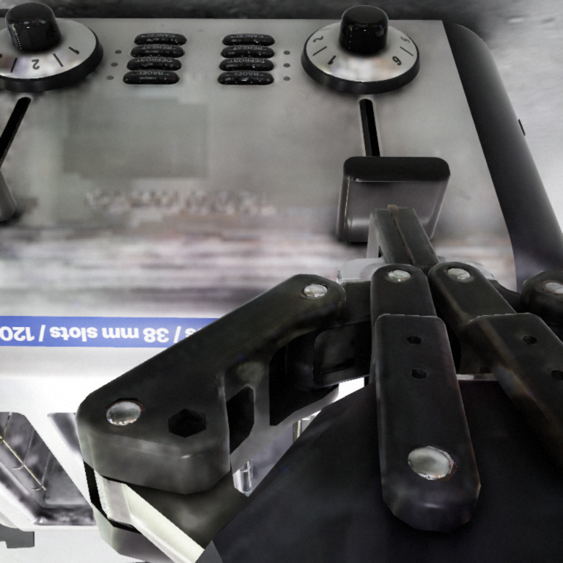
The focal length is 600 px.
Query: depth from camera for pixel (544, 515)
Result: Approx. 7.6 cm
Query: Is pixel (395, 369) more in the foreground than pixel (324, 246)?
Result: Yep
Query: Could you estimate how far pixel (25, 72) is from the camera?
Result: Approx. 24.5 cm
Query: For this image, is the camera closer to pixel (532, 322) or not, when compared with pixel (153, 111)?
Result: Yep
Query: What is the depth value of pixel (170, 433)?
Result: Approx. 8.5 cm
